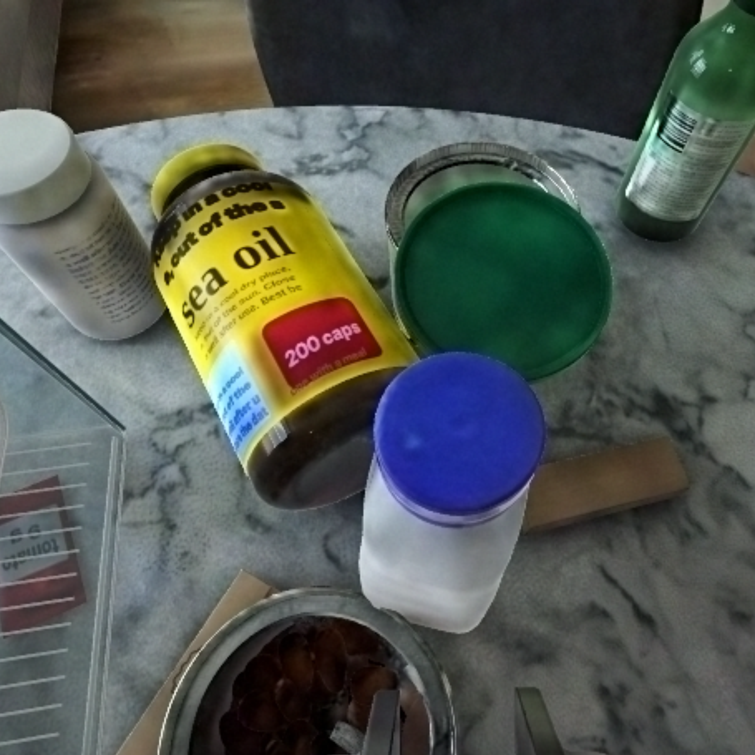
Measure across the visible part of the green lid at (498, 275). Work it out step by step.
Real size: about 8.6 cm
Opposite edges: (398, 248), (610, 307)
Size in pixels = sqrt((610 - 398)^2 + (307 - 248)^2) = 220 px
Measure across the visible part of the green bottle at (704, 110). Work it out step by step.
Real size: about 4.9 cm
Opposite edges: (660, 88), (754, 136)
Size in pixels = sqrt((754 - 660)^2 + (136 - 88)^2) = 106 px
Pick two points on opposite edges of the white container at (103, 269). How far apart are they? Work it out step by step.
Real size: about 4.9 cm
Opposite edges: (33, 282), (134, 222)
Size in pixels = sqrt((134 - 33)^2 + (282 - 222)^2) = 117 px
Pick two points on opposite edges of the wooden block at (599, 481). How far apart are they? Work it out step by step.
Real size: about 2.7 cm
Opposite edges: (592, 453), (608, 514)
Size in pixels = sqrt((608 - 592)^2 + (514 - 453)^2) = 63 px
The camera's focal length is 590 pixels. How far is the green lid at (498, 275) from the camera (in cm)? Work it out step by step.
Distance = focal length * real size / size in pixels = 590 * 8.6 / 220 = 23.1 cm
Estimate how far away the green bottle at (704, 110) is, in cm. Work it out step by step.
Distance = focal length * real size / size in pixels = 590 * 4.9 / 106 = 27.3 cm
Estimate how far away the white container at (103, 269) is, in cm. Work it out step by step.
Distance = focal length * real size / size in pixels = 590 * 4.9 / 117 = 24.7 cm
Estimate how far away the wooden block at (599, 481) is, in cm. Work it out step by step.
Distance = focal length * real size / size in pixels = 590 * 2.7 / 63 = 25.3 cm
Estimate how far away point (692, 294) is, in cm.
31.7
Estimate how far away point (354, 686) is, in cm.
20.0
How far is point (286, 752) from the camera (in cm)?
19.7
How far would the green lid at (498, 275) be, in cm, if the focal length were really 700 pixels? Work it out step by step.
Distance = focal length * real size / size in pixels = 700 * 8.6 / 220 = 27.4 cm
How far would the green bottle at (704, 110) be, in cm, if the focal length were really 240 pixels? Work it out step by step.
Distance = focal length * real size / size in pixels = 240 * 4.9 / 106 = 11.1 cm
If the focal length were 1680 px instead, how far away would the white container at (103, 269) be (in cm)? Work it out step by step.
Distance = focal length * real size / size in pixels = 1680 * 4.9 / 117 = 70.4 cm
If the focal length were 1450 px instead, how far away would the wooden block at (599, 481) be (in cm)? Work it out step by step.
Distance = focal length * real size / size in pixels = 1450 * 2.7 / 63 = 62.1 cm
